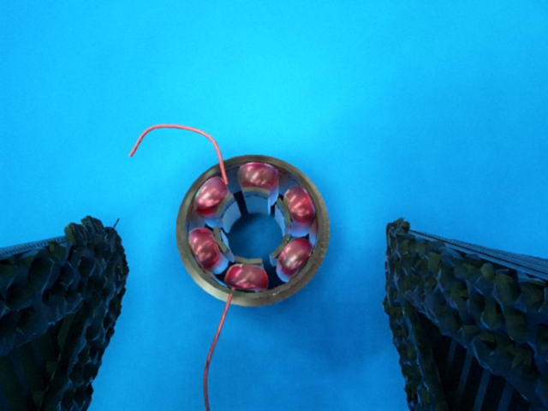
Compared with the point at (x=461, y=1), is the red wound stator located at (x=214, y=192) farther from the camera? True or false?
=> false
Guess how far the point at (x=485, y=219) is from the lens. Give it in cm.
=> 12.2cm
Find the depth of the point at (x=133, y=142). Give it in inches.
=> 5.0in
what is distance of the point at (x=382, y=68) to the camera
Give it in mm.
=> 133mm
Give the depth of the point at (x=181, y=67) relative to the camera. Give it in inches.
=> 5.2in
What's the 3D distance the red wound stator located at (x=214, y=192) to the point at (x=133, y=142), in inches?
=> 1.7in
